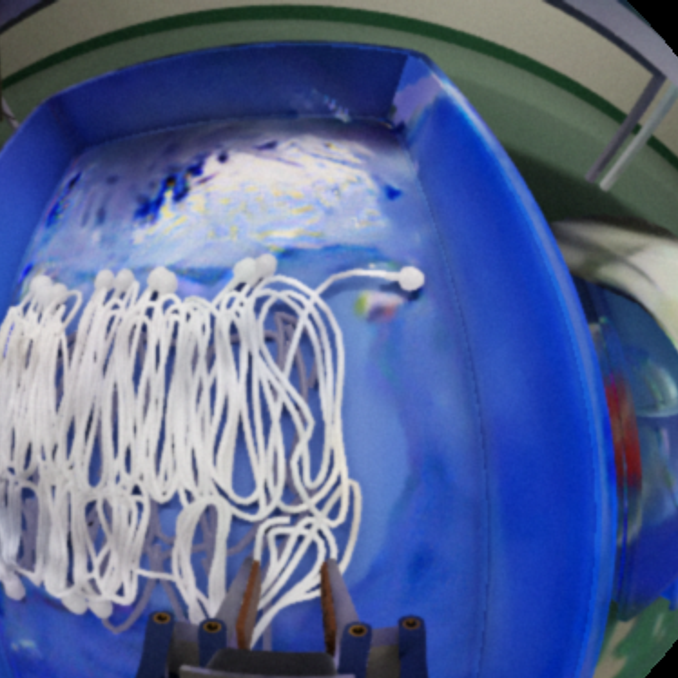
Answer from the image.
Tell me the horizontal and vertical moves to align the end effector with the looped white cords located at 122,399.

Correction is 9.7 centimeters left and 8.8 centimeters up.

how should the end effector move to reach the point at 182,468, relative to itself

Travel 5.7 centimeters left, 5.3 centimeters up and 1.6 centimeters forward.

After a 4 centimeters push forward along its pointing axis, is the end effector still shy of the looped white cords located at 122,399?

no

Tell me how to nudge the arm so it's aiming right at the point at 312,283.

That's 1.3 centimeters right and 16.3 centimeters up.

Relative to where the hand is now, is the point at 245,423 left or right?

The point at 245,423? left.

